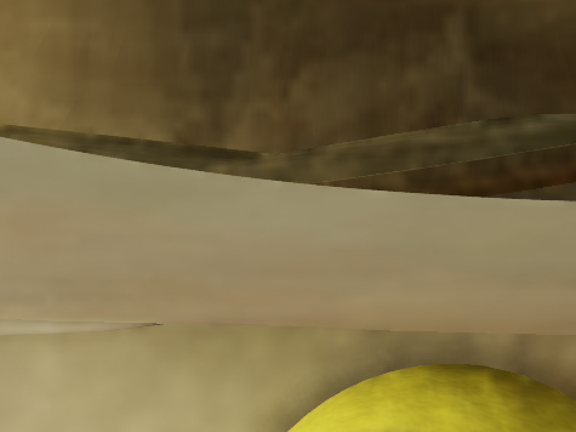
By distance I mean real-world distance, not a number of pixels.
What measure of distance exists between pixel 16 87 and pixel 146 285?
19.45 inches

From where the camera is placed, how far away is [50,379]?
155mm

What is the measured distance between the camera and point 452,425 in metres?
0.122

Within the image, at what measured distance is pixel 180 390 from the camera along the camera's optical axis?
6.17 inches

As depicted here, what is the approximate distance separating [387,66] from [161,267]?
1.647 ft

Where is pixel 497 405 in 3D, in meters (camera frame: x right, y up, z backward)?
(0.026, -0.024, -0.125)

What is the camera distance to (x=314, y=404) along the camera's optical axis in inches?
6.25

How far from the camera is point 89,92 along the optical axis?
20.03 inches

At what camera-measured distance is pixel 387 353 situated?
0.159 m

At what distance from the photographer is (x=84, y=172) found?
0.019 m

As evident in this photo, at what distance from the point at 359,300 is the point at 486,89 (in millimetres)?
504

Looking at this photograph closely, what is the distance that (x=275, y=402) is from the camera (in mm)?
158

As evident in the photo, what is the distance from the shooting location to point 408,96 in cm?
51.3

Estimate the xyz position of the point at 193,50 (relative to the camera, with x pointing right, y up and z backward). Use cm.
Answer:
(-4.6, 8.2, -52.2)

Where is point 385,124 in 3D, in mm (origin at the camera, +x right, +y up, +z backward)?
(48, 45, -507)

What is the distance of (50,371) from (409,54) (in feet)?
1.291
